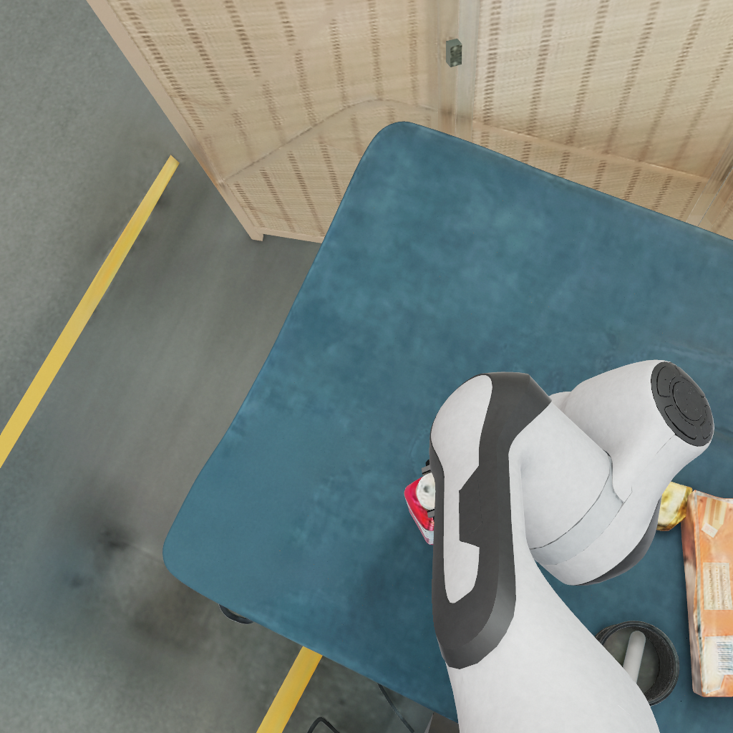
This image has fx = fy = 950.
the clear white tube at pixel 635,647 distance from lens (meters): 1.08
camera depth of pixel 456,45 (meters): 1.25
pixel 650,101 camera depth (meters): 1.42
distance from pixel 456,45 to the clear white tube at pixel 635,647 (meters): 0.78
